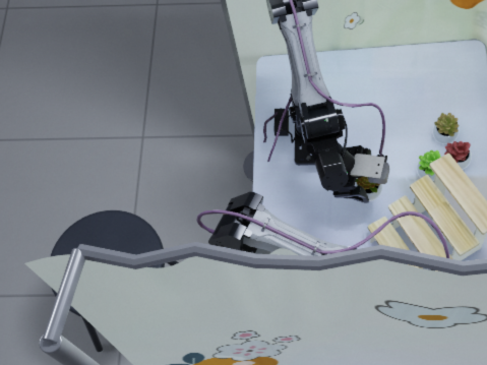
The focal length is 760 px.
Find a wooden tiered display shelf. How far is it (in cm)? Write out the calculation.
Position in the image: (436, 199)
Edges: (416, 180), (482, 243)
Apparent size = sqrt((482 - 416)^2 + (243 - 180)^2) = 91 px
Physical size: about 20.6 cm
Distance from the camera = focal length * physical size / apparent size = 760 * 20.6 / 91 = 172.0 cm
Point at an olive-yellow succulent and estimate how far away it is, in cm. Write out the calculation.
Position in the image: (444, 125)
Edges: (433, 128), (459, 128)
Apparent size = 459 - 433 = 26 px
Physical size: about 6.3 cm
Distance from the camera = focal length * physical size / apparent size = 760 * 6.3 / 26 = 184.2 cm
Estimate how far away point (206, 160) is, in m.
2.727
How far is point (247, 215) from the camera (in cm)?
132.1
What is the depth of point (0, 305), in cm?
254.2
